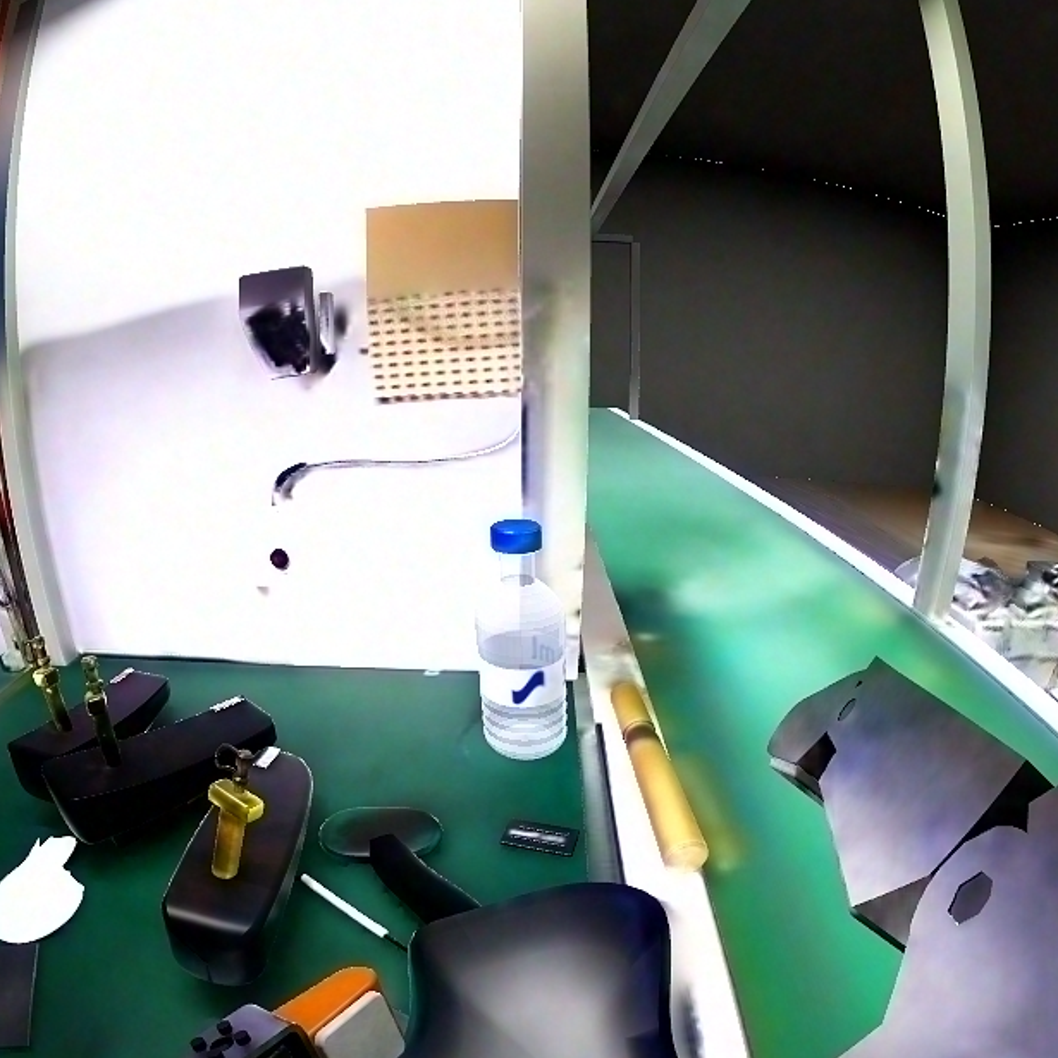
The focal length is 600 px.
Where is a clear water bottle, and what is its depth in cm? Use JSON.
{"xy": [537, 623], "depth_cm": 42.2}
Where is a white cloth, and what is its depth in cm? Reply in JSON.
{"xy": [47, 895], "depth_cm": 29.2}
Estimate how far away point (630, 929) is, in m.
0.266
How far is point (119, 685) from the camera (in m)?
0.481
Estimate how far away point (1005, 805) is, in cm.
4.1
